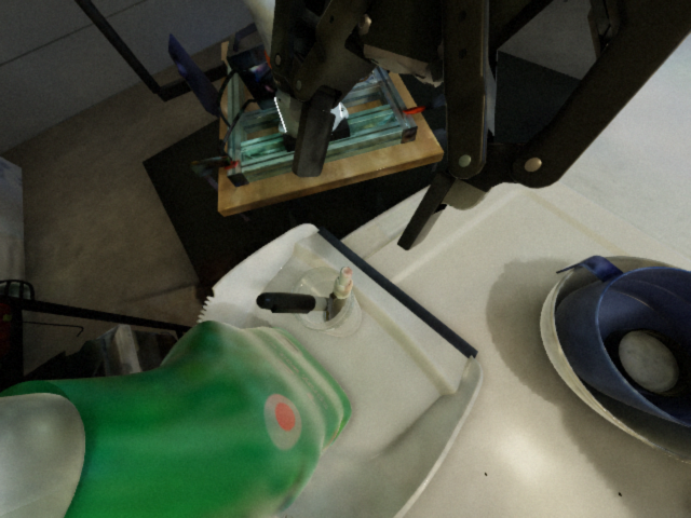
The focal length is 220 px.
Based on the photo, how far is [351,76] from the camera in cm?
11.1

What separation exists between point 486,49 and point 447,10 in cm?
1.7

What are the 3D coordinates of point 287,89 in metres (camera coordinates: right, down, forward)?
(-0.120, -0.354, 0.455)

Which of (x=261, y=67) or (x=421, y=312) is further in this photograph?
(x=261, y=67)

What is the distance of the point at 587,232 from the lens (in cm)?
24.9

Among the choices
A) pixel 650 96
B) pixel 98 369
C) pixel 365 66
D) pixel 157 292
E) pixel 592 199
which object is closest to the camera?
pixel 365 66

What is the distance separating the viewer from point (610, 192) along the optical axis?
35.2 cm

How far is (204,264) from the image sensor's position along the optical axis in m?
1.535

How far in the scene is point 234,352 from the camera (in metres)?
0.113

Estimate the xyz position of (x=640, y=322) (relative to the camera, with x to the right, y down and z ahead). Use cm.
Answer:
(25.9, 5.5, 19.2)

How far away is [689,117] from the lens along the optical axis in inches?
15.66

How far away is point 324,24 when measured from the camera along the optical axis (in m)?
0.089

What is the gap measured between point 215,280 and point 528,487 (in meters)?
1.655

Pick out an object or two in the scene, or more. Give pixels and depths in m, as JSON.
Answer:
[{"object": "pen", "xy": [346, 285], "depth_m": 0.116}]

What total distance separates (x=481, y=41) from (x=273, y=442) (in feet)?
0.497

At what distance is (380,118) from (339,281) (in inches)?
24.74

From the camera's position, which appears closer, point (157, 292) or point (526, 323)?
point (526, 323)

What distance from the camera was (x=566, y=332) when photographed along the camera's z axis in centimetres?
18.3
